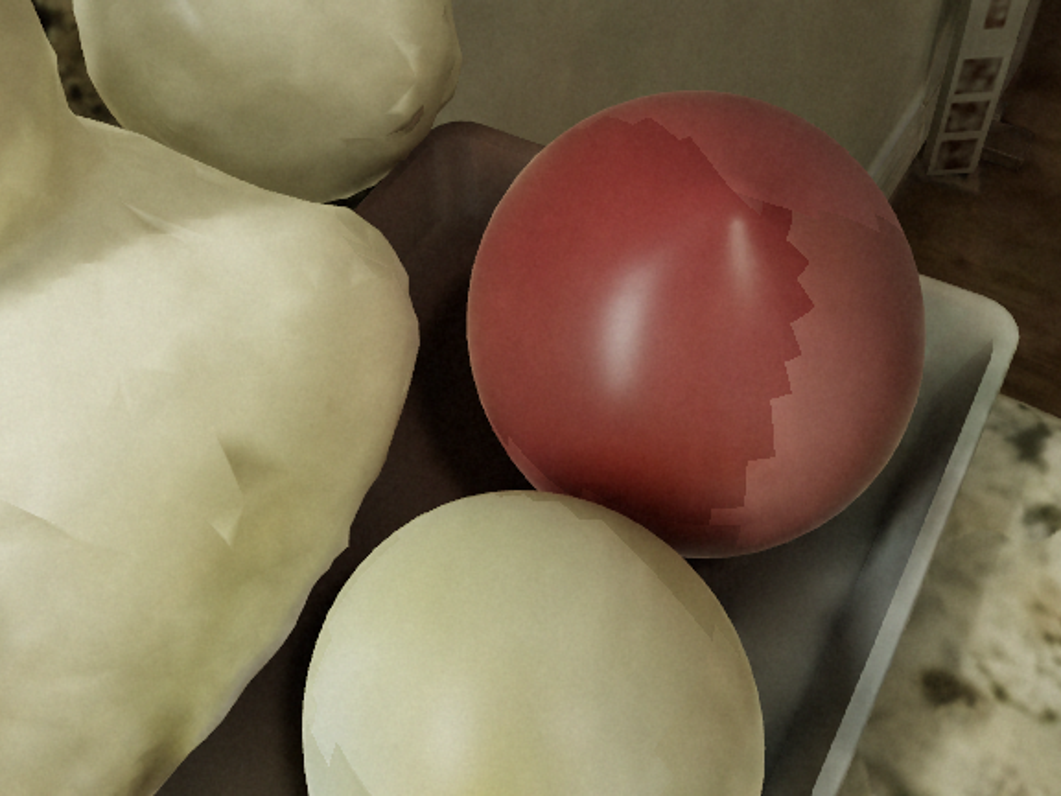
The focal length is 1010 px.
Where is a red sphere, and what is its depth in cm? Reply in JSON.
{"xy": [647, 332], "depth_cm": 17.0}
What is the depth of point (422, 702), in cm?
14.0
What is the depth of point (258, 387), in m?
0.176
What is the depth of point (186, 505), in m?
0.165
